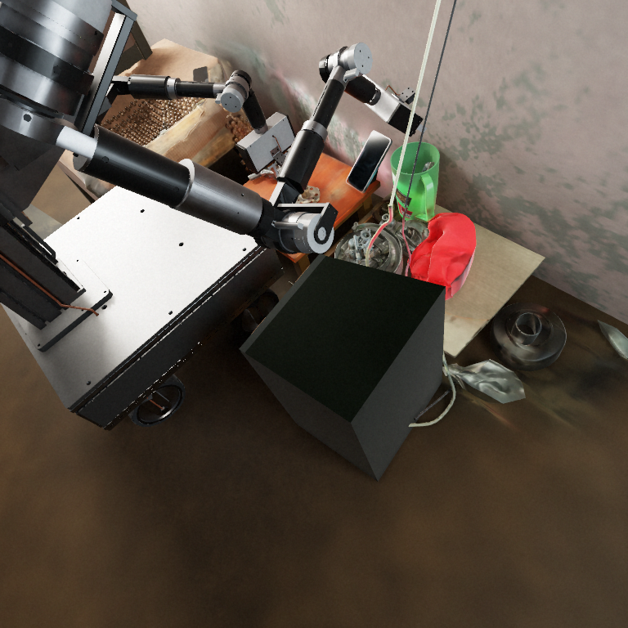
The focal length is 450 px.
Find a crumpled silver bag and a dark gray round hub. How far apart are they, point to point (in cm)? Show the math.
Crumpled silver bag: at (482, 378), depth ~ 104.2 cm
Dark gray round hub: at (513, 339), depth ~ 108.9 cm
Difference in the image plane ~ 12.6 cm
Depth difference = 108.9 - 104.2 = 4.7 cm
Distance = sqrt(difference in the image plane**2 + depth difference**2) = sqrt(12.6**2 + 4.7**2) = 13.4 cm
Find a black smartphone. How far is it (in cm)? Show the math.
Location: (368, 160)
Edge pixels: (354, 188), (383, 134)
Size in the image = sqrt((383 - 354)**2 + (188 - 134)**2) = 61 px
Real size ~ 16.4 cm
Distance = focal length * real size / size in the image = 450 * 16.4 / 61 = 121.0 cm
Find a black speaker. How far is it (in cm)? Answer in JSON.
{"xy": [338, 368], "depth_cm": 75.2}
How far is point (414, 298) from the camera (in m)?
0.79
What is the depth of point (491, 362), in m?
1.07
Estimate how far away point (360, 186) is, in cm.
128.9
